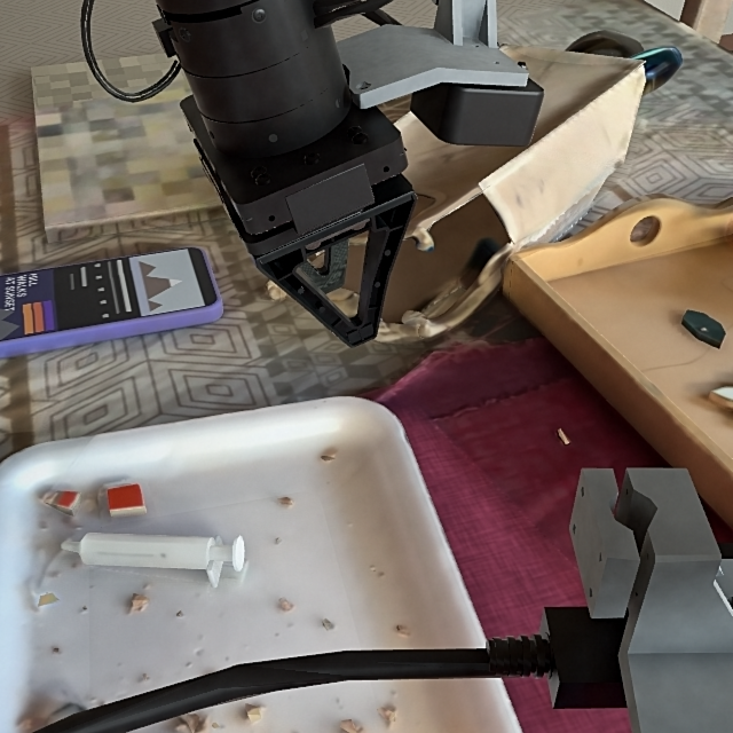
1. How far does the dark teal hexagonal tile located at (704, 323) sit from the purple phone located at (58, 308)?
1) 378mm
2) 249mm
1
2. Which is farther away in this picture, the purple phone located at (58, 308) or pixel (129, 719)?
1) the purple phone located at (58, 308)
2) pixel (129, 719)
1
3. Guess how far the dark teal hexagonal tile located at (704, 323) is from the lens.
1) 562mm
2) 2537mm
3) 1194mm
1
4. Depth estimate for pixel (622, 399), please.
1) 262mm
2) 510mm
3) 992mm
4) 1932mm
2
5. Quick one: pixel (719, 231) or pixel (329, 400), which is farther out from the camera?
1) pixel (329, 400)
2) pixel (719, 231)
2
